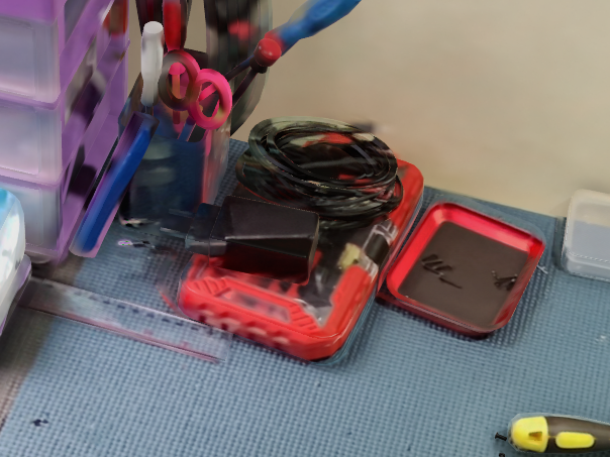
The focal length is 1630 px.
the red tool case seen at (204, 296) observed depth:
102 cm
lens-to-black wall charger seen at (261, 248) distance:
102 cm
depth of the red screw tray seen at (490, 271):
109 cm
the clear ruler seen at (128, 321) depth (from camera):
103 cm
